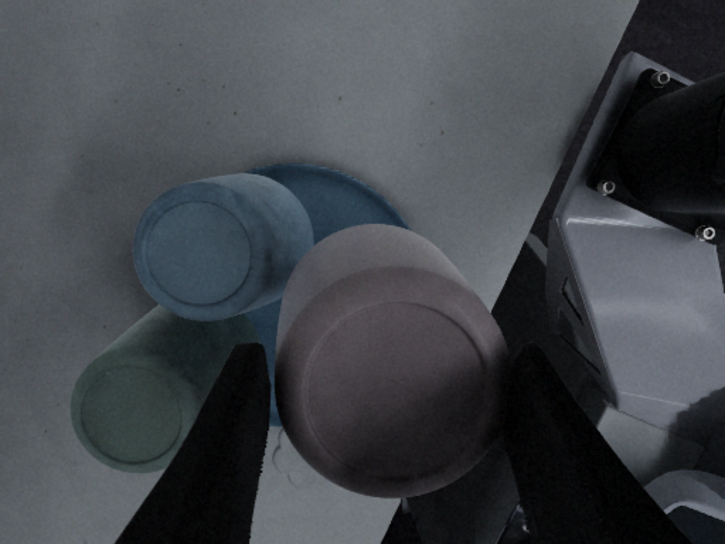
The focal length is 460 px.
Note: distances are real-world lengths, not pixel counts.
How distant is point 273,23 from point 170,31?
0.068 meters

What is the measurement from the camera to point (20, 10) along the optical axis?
0.983ft

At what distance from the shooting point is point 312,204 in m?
0.314

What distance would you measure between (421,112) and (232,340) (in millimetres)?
191

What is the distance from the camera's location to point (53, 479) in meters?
0.342

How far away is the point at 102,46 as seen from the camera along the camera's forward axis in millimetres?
303

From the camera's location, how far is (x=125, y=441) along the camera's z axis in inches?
7.67

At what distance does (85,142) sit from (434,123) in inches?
9.19

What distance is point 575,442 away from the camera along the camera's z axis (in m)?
0.083

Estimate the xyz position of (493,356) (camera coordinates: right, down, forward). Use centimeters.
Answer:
(3.0, 1.9, 10.5)

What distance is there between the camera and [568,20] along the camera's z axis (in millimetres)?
303

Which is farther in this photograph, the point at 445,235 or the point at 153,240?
the point at 445,235

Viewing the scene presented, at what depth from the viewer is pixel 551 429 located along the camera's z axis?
8.9 centimetres

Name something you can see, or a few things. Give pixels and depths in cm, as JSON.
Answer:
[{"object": "blue cup", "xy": [184, 228], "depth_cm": 18.2}, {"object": "pink cup", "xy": [388, 408], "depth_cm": 10.6}]

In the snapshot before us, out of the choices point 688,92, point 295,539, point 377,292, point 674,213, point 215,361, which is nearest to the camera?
point 377,292

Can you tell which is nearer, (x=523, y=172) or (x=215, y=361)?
(x=215, y=361)

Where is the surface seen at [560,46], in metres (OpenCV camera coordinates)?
(0.130, -0.149, 0.305)

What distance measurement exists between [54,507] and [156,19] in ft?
1.163
